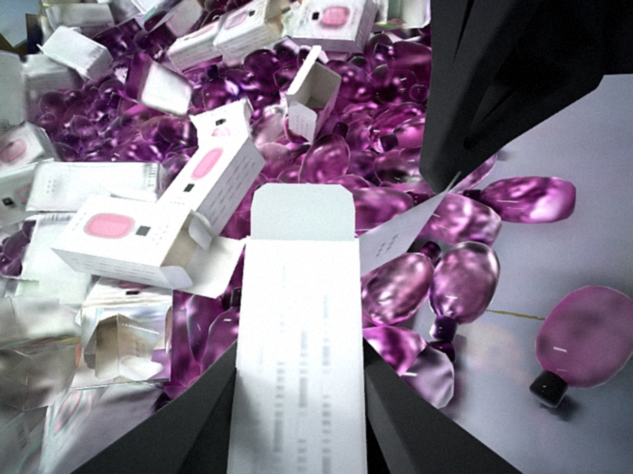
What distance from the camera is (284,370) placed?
0.086 metres

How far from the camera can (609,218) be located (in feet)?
0.871

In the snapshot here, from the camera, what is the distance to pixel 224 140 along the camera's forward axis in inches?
12.18

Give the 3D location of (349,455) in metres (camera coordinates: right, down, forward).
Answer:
(0.007, 0.044, 0.080)

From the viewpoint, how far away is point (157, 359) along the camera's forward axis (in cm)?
22.5

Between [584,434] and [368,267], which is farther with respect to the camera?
[584,434]

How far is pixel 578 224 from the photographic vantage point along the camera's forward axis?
271 mm

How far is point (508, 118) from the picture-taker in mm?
134

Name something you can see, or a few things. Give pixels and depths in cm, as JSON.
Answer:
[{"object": "white box", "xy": [304, 330], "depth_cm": 8.9}, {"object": "pink bottle", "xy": [588, 337], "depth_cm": 20.2}]

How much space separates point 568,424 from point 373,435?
161 mm

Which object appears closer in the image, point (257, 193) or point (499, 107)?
point (257, 193)

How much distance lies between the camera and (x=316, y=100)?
16.56 inches

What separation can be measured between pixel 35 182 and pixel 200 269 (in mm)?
200

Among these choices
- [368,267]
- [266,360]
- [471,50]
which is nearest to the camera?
[266,360]

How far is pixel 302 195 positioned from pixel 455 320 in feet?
0.594

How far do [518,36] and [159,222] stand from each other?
0.220m

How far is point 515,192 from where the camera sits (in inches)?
11.10

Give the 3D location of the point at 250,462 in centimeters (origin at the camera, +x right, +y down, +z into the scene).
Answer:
(-1.3, 4.5, 7.9)
